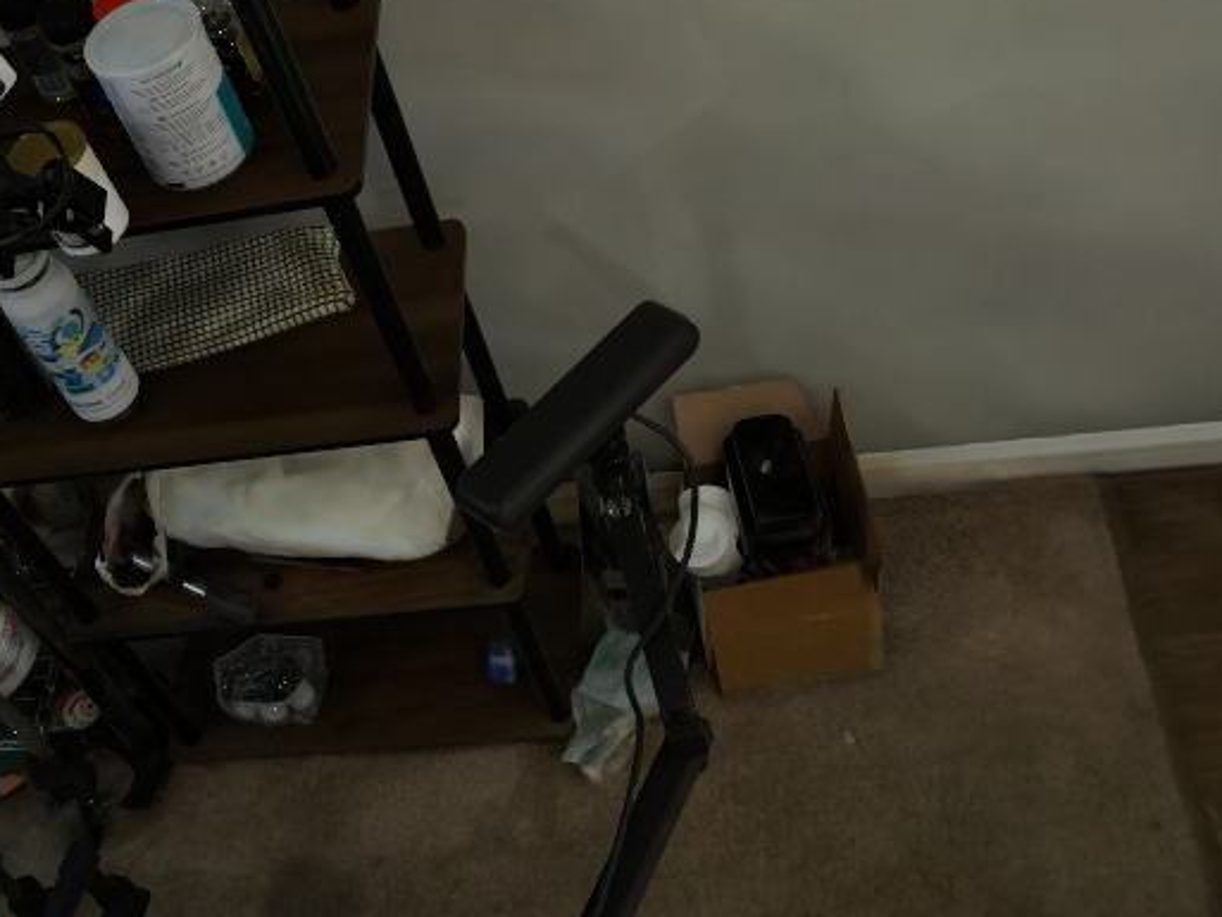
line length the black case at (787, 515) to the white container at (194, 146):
0.96 m.
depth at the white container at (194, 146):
1.34 m.
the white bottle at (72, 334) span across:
0.08 m.
